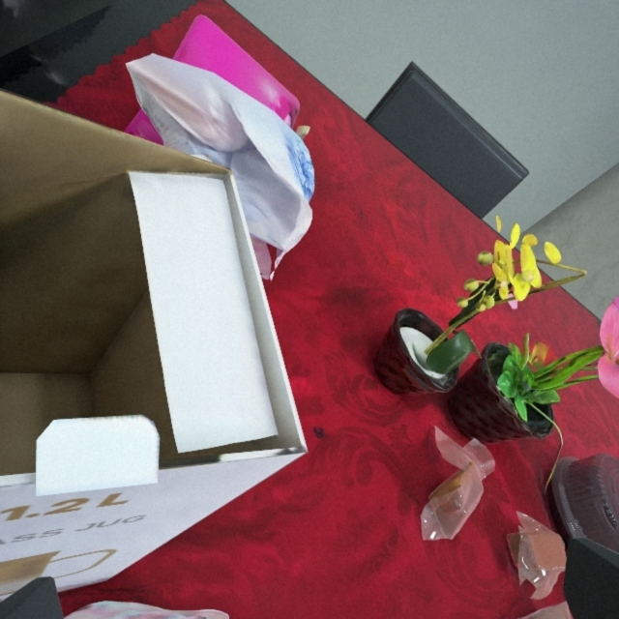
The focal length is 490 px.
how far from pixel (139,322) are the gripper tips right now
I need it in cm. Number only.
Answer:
28.4
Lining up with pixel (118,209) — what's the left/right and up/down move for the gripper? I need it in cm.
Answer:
10.0 to the left, then 5.5 up
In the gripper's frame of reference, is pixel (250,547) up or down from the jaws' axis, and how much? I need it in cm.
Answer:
23.7 down
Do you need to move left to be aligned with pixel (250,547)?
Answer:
Yep
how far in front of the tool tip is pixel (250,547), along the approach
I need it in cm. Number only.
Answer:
27.3
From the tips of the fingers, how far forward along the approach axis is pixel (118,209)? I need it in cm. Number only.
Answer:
20.8
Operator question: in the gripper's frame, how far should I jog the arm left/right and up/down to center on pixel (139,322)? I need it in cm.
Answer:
11.0 to the left, then 2.9 down
